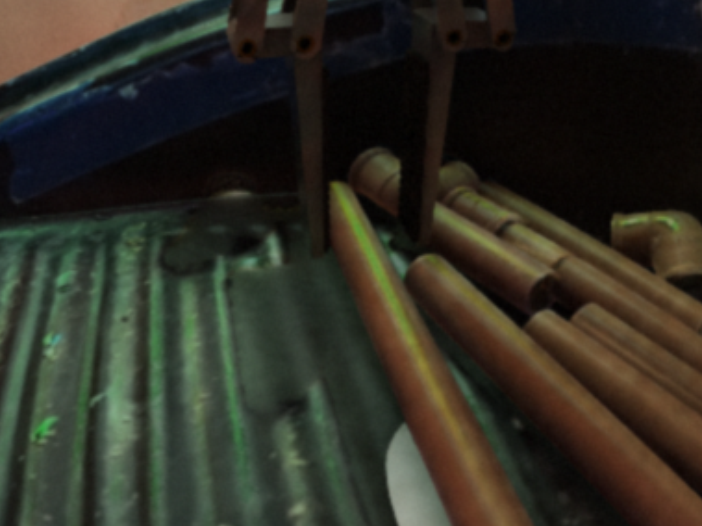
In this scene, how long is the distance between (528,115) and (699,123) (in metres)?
0.085

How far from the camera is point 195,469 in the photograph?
193mm

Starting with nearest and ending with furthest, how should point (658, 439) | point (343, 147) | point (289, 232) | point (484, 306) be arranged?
1. point (658, 439)
2. point (484, 306)
3. point (289, 232)
4. point (343, 147)

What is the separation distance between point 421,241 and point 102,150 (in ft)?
0.577

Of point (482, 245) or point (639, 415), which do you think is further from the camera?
point (482, 245)

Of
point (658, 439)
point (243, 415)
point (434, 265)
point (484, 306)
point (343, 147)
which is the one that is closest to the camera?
point (658, 439)

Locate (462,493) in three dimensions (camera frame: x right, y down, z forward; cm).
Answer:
(2.9, 6.0, 16.9)

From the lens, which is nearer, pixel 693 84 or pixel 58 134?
pixel 693 84

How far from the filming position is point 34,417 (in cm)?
20.8

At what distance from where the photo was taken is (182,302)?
267 millimetres

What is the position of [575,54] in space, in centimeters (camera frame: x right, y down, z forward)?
(10.5, -9.9, 30.0)

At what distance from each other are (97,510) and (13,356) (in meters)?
0.088

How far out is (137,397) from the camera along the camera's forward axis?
0.219 m

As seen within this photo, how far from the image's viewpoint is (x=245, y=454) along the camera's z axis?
198 mm

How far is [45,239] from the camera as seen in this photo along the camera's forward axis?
0.309m

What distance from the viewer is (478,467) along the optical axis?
17.3 centimetres

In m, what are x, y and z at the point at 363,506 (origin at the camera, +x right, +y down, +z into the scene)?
(0.003, 0.068, 0.181)

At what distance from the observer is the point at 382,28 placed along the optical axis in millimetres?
323

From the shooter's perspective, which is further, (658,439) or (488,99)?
(488,99)

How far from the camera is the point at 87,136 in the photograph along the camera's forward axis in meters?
0.328

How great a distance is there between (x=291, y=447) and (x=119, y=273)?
0.128 meters

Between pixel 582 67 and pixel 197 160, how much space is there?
196mm

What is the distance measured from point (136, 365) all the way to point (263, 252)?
0.289 feet
